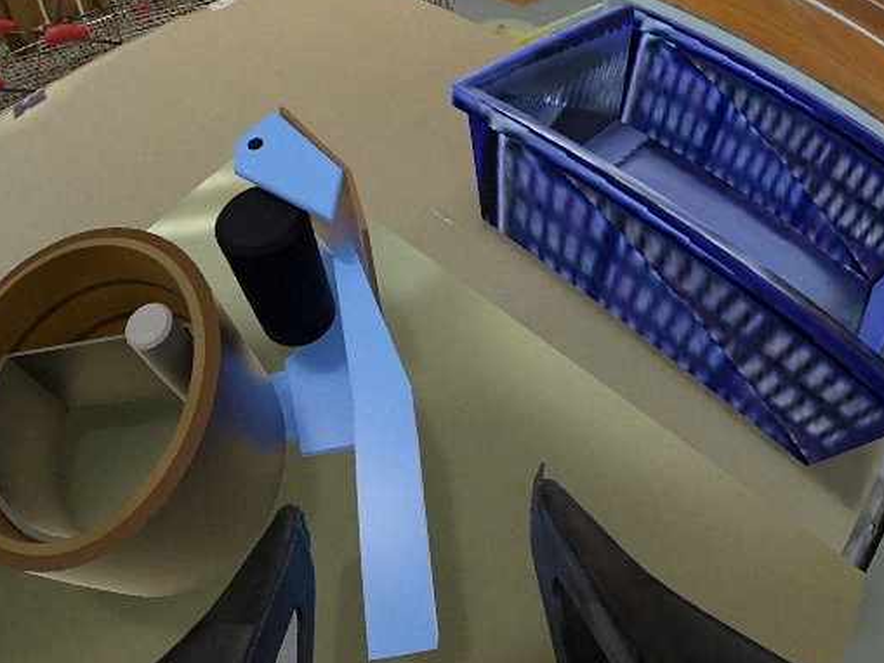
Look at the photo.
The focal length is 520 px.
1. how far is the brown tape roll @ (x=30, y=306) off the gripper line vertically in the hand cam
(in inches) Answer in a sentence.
In the eye-in-hand camera, the up/down gap between the gripper's aim and the brown tape roll @ (x=30, y=306) is 1 in up.
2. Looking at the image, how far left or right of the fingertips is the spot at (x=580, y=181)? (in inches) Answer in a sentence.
To be in line with the spot at (x=580, y=181), the fingertips should slide 5 in right.
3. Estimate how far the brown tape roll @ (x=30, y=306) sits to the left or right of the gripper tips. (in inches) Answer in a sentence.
The side-to-side move that centers the gripper on the brown tape roll @ (x=30, y=306) is 4 in left.
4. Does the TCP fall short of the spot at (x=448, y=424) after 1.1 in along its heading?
yep
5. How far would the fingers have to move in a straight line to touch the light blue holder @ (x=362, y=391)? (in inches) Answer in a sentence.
Distance from the claw tips to the light blue holder @ (x=362, y=391) is estimated at 1 in.
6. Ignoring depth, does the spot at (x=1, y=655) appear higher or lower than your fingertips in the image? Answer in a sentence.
In the image, the spot at (x=1, y=655) appears lower than the fingertips.
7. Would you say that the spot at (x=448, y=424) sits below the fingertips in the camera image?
Nope.
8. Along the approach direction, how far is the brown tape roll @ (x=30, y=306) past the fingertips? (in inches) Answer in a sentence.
The brown tape roll @ (x=30, y=306) lies ahead of the gripper tips, along the gripper axis, by 2 in.
